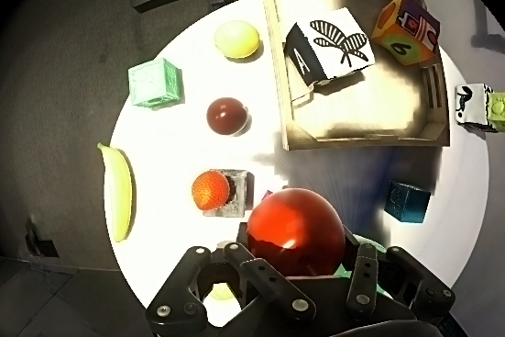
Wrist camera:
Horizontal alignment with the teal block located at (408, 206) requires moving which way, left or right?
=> right
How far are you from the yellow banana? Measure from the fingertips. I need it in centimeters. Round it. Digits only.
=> 26
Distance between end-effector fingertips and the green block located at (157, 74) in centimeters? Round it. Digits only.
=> 25
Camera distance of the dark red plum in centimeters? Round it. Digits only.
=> 23
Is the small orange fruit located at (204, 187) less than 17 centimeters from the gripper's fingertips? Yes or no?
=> yes
